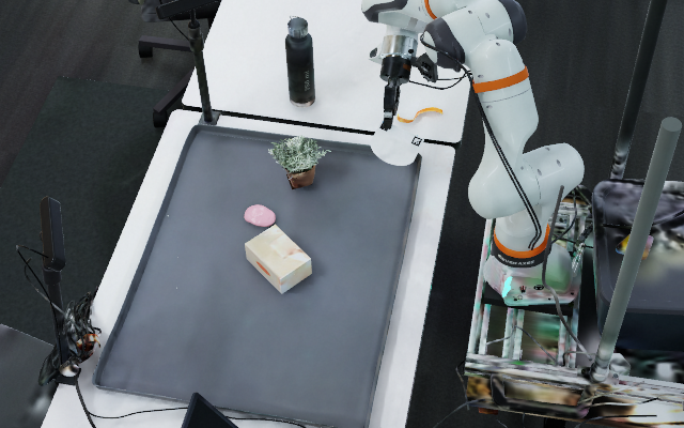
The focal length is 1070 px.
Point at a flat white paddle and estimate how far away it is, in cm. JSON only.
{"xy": [392, 153], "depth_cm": 262.1}
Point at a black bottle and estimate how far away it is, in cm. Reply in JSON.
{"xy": [306, 87], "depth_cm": 282.1}
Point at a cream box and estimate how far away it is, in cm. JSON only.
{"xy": [266, 250], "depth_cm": 250.1}
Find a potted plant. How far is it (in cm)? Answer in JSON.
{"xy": [300, 157], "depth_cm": 260.9}
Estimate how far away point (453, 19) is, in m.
2.19
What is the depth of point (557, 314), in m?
2.45
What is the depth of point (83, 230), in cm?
358.5
